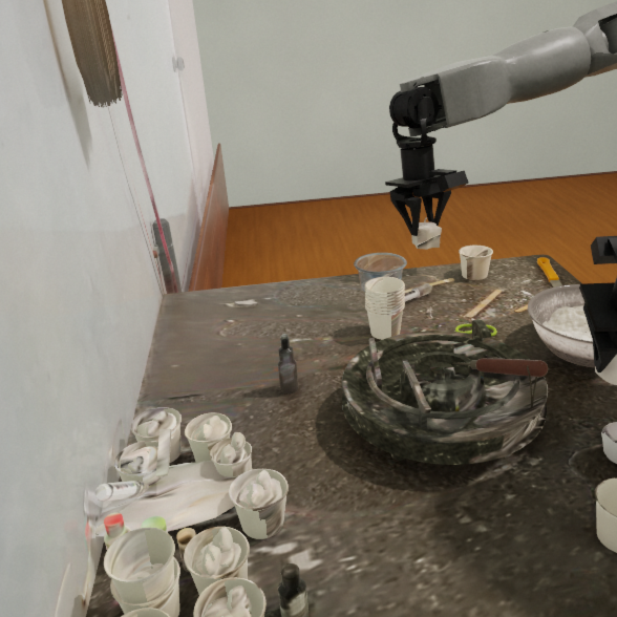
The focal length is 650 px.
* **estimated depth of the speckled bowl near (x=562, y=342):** 0.872 m.
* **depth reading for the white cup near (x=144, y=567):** 0.584 m.
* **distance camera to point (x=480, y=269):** 1.160 m.
